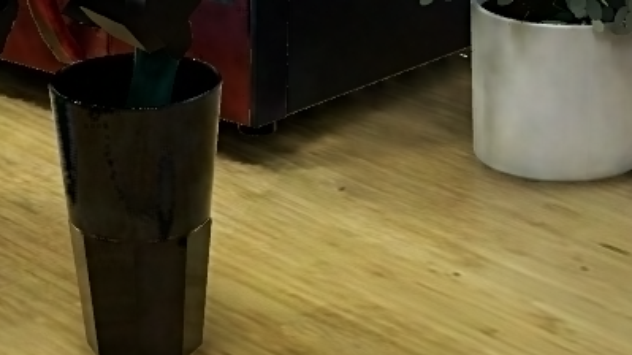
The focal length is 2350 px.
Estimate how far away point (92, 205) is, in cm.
103.7
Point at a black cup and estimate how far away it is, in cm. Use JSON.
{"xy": [125, 173], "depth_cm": 102.1}
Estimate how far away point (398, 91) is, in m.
1.406
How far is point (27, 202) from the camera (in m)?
1.267
